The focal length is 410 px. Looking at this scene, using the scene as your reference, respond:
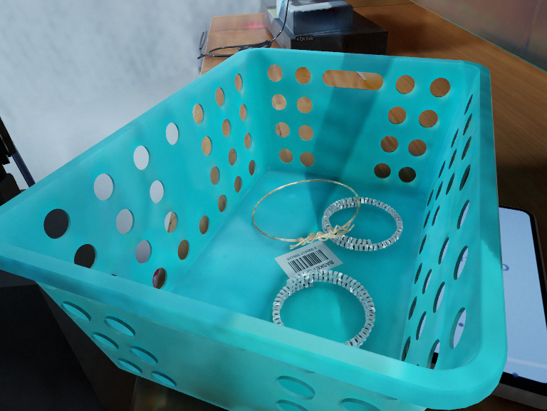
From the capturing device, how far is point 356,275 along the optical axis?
0.30m

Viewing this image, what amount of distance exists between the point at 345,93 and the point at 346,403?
0.25 meters

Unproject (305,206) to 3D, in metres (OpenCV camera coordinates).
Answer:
(0.028, 0.001, 0.370)

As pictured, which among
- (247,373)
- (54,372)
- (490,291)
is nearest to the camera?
(490,291)

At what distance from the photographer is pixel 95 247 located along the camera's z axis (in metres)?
0.23

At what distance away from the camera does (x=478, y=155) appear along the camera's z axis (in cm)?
21.0

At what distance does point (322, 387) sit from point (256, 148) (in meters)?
0.28

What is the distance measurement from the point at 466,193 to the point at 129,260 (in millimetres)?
196

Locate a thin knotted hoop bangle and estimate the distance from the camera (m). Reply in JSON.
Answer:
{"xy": [331, 235], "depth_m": 0.312}

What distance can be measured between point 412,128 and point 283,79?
0.408 ft

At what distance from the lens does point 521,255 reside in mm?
296

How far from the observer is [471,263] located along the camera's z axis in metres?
0.16

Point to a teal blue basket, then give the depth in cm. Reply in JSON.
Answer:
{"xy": [180, 325], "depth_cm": 13.7}

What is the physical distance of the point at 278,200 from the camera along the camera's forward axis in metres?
0.38

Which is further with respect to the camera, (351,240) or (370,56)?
(370,56)

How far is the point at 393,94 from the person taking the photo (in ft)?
1.15

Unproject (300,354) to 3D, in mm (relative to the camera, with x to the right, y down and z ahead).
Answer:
(8, 44, 121)

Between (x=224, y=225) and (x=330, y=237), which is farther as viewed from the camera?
(x=224, y=225)

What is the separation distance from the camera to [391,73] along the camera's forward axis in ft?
1.13

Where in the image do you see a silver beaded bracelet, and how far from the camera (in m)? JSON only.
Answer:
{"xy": [349, 282], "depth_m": 0.278}
